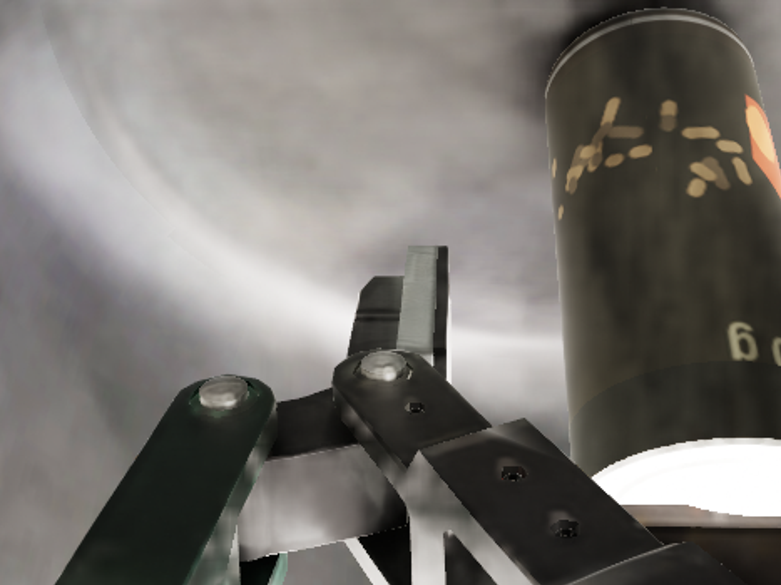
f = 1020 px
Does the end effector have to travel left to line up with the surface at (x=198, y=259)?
Yes.
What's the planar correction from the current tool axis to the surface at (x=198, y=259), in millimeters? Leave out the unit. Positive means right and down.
[-91, 27]
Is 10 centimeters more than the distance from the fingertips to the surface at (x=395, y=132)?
Yes.
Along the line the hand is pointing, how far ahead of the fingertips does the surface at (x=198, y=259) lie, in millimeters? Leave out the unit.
65
